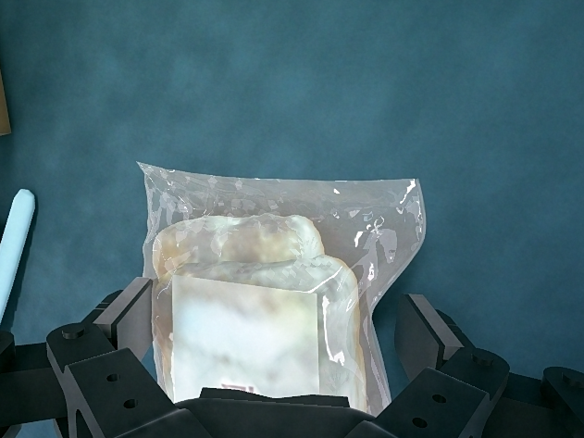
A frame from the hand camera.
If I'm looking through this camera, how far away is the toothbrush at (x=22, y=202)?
203 mm
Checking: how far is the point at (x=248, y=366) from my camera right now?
123 mm
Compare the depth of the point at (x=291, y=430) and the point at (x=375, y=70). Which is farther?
the point at (x=375, y=70)
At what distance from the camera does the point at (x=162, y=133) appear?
175 mm
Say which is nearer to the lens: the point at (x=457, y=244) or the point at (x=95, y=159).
the point at (x=457, y=244)
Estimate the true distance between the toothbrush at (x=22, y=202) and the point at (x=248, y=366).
157 mm
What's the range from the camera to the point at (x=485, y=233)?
142 mm
